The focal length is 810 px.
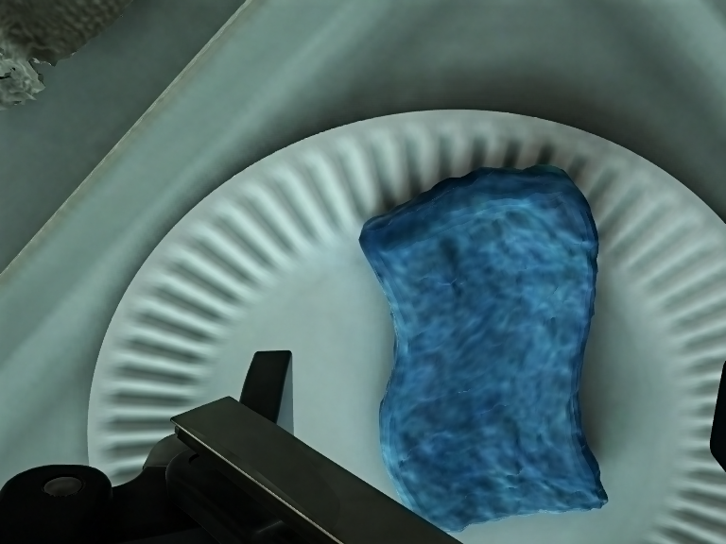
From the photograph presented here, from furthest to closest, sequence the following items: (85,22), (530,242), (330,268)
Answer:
(85,22) → (330,268) → (530,242)

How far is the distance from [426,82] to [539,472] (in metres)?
0.13

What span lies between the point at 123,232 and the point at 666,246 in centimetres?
16.3

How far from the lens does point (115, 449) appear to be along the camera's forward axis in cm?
26.1

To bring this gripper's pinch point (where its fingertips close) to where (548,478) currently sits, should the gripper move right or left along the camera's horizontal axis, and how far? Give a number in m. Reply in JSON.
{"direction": "right", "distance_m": 0.031}

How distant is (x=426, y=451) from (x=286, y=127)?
10.9cm

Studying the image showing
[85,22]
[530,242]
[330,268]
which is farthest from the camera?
[85,22]

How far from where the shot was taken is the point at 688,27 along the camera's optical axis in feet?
0.75

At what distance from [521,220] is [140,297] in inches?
4.51

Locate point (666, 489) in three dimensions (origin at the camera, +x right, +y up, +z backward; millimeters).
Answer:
(104, -75, -277)

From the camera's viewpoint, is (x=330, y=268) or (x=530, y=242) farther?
(x=330, y=268)

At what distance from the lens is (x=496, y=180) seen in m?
0.23

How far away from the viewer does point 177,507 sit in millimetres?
109

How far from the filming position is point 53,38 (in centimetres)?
32.5

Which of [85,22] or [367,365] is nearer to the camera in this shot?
[367,365]

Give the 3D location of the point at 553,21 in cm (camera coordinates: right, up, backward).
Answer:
(5.4, 7.1, -22.8)

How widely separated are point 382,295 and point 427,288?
2.7 cm

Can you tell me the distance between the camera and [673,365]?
0.855 feet

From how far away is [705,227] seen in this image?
238mm

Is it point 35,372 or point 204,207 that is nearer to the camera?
point 204,207

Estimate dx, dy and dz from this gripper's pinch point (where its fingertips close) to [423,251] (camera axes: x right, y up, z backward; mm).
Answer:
(-11, 26, -55)

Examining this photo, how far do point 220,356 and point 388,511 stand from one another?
0.580 feet

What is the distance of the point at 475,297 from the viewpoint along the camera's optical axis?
9.12 inches

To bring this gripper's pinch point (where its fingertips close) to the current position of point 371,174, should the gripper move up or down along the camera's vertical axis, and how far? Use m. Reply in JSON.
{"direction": "up", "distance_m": 0.049}

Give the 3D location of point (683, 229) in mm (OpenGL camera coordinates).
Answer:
(95, 13, -240)

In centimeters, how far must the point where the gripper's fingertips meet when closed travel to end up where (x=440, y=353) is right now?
7.0

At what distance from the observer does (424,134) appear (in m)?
0.23
